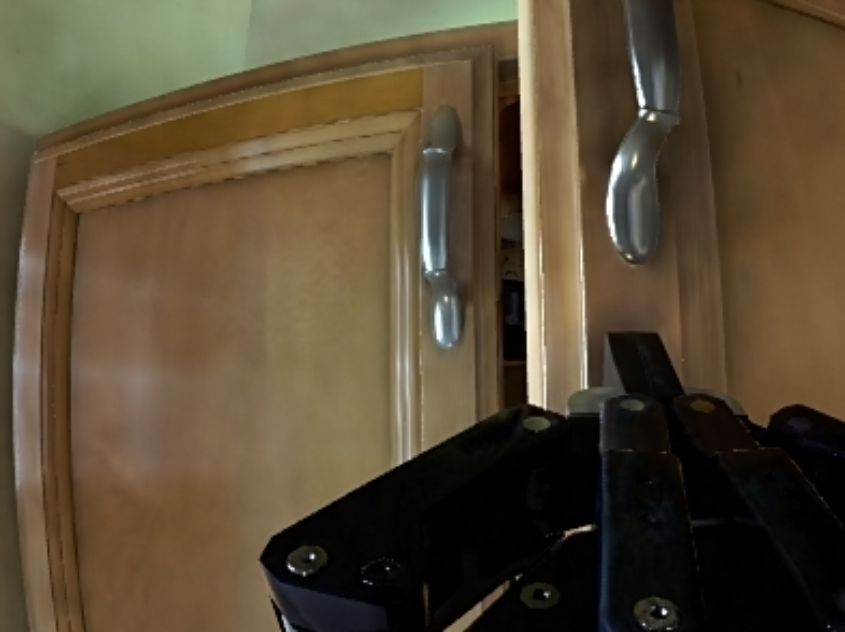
fingertip approach offset of the surface at <274, 291>: 8 inches
fingers to the surface at <381, 362> forward along the gripper's pointing direction: 7 inches
fingertip-to-surface at <749, 65> displacement: 2 inches to the right, 3 inches up, 3 inches forward
